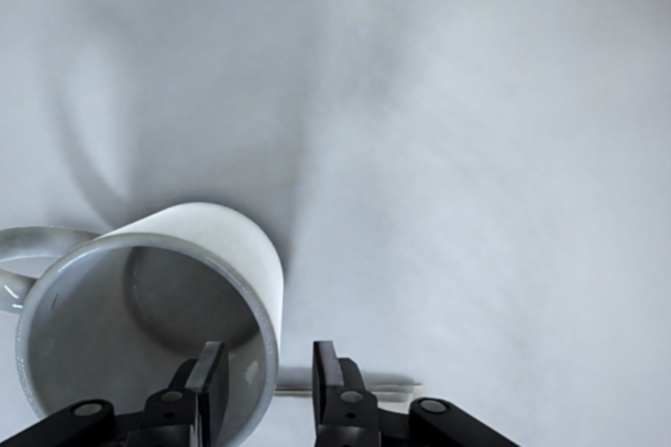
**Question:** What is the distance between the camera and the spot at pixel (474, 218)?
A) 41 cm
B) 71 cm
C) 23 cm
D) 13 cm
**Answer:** C)

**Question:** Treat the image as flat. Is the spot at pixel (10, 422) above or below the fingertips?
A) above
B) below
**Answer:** B)

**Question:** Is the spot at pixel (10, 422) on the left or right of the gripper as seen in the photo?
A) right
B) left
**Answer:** B)

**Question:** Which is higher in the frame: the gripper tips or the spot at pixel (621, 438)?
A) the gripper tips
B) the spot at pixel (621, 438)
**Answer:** A)

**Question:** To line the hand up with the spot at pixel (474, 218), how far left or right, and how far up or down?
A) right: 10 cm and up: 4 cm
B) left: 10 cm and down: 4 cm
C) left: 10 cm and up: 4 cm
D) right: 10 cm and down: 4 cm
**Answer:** A)

